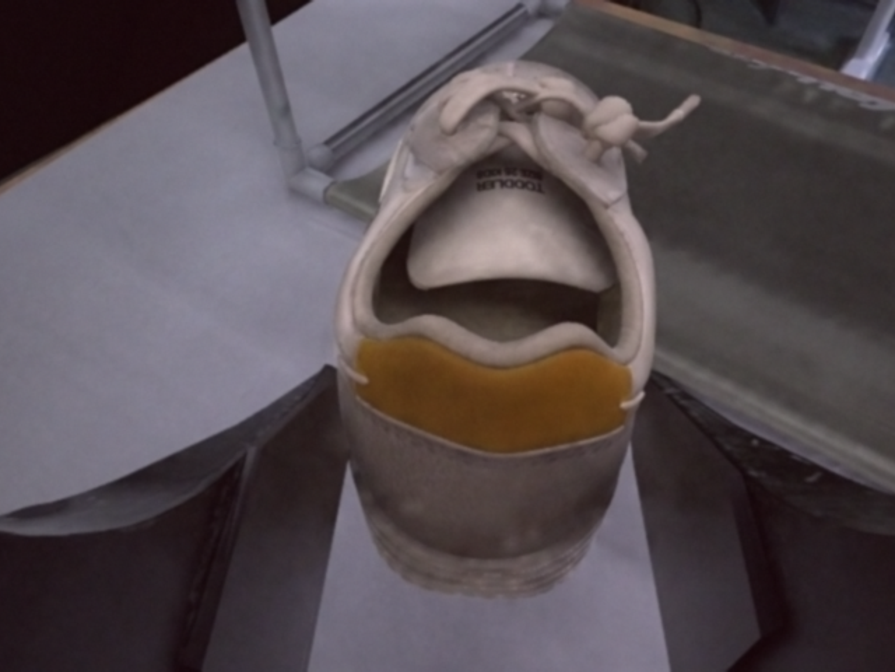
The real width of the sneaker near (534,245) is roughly 2.3 inches.
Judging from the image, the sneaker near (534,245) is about 4.4 inches long.
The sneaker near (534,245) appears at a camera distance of 5.5 inches.
